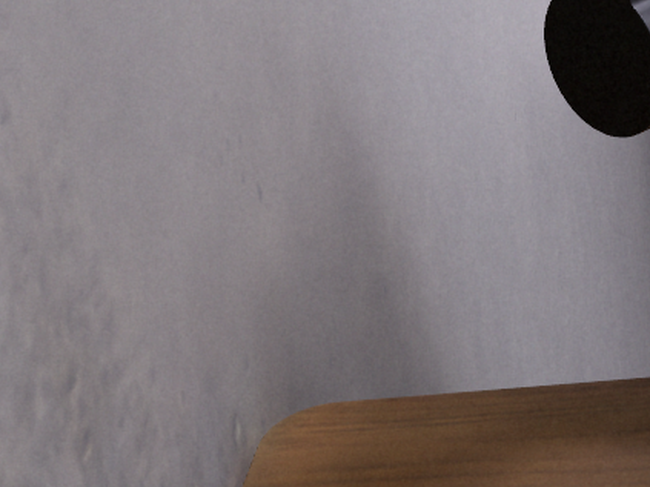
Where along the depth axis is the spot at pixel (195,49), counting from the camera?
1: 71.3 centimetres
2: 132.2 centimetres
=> 1: 71.3 centimetres
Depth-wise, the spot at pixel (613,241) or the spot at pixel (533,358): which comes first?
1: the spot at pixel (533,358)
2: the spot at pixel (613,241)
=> 1: the spot at pixel (533,358)
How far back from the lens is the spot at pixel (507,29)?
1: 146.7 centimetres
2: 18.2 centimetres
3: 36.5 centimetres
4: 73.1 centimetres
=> 1: 146.7 centimetres
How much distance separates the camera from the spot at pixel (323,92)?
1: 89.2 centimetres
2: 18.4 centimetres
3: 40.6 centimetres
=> 1: 89.2 centimetres
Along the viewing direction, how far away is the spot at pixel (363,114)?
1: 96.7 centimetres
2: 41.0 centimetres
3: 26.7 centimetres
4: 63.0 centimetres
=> 1: 96.7 centimetres
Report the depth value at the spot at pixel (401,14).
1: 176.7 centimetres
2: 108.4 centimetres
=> 2: 108.4 centimetres
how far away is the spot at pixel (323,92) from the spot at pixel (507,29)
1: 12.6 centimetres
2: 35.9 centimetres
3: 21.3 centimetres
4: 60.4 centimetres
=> 4: 60.4 centimetres
